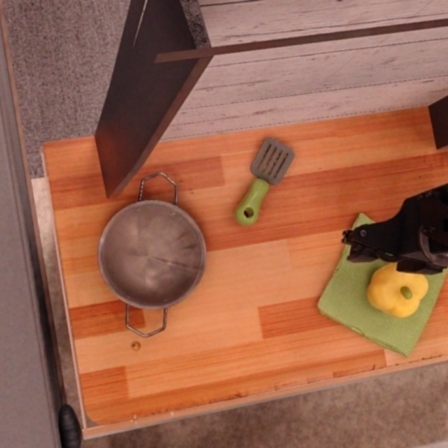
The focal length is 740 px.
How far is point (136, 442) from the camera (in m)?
1.205
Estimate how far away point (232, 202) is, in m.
0.714
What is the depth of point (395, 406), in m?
1.270
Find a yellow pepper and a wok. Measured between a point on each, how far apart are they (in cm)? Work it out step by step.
Yellow pepper: pixel (405, 288), depth ~ 65.8 cm
Wok: pixel (157, 271), depth ~ 69.8 cm
Difference in the image plane ~ 22.2 cm
Depth difference = 69.8 - 65.8 = 4.0 cm
Distance = sqrt(difference in the image plane**2 + depth difference**2) = sqrt(22.2**2 + 4.0**2) = 22.6 cm
